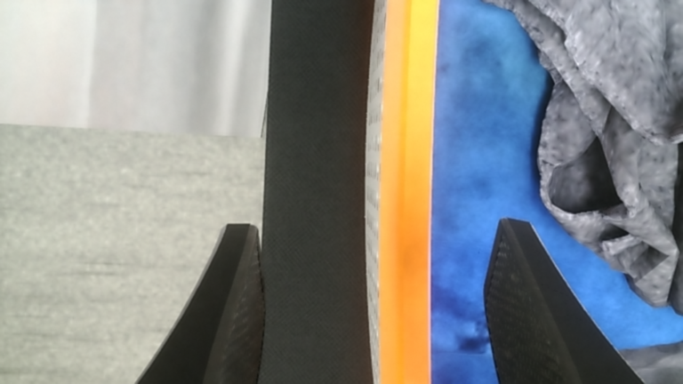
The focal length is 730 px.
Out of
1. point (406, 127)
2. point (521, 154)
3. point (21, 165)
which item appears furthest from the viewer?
point (21, 165)

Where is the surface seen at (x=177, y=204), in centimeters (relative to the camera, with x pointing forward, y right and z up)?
(107.8, -24.4, -1.9)

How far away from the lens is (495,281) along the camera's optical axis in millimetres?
128

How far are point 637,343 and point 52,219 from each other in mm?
970

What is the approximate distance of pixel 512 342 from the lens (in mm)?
120

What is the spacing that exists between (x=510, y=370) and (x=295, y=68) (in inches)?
9.26

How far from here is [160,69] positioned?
28.2 centimetres

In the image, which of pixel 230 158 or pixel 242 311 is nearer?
pixel 242 311

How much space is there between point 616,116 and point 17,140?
1012mm

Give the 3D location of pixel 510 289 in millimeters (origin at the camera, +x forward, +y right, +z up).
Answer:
(119, 28, -16)

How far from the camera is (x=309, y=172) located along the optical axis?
0.338m

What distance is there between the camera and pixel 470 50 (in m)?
0.244

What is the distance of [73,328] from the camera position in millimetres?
1086

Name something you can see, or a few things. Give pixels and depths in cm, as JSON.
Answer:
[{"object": "grey plastic laundry basket", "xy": [391, 304], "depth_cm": 15.2}]

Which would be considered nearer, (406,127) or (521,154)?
(406,127)

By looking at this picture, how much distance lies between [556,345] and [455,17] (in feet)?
0.499

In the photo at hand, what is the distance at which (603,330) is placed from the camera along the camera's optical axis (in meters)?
0.266

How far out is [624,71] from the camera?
21.4 cm
